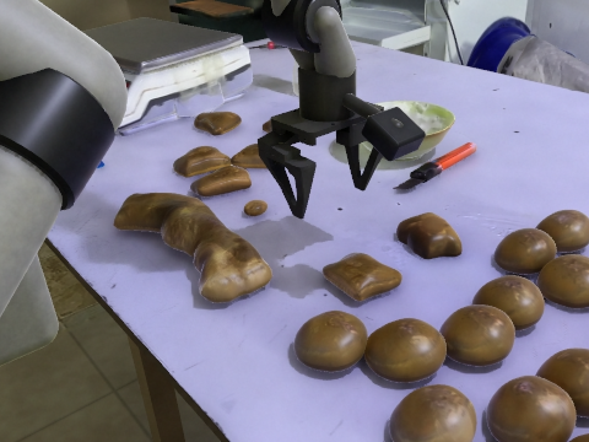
Which one is less deep in the scene, the brown dough portion @ 444,240 or the dough ball @ 513,415? Reply in plain English.
Answer:
Going with the dough ball.
Is the surface at 531,382 nearer the camera than the surface at 223,228 is?
Answer:
yes
Would the surface at 166,392 be more than 70 cm from the camera in this shot?
Answer:
yes
For this image, determine the depth of the surface at 334,104. In cm, please. Reply in plain English.
Answer:
It's 57.5 cm away.
Depth to the surface at 484,237, please. In cm, please. Reply in plain English.
Answer:
Maybe 70.3 cm.
How far is the surface at 269,346 from me, looking through this camera? In cm, please. Reply in plain English.
Answer:
It's roughly 55.9 cm from the lens.
120 cm — is the surface at 79,397 closer than that to the camera?
Answer:
no
What is the Euclidean distance between the dough ball @ 513,415 and the brown dough portion @ 444,240? In cm, please. Reply in plain English.
Answer:
Somewhere around 25.9 cm.
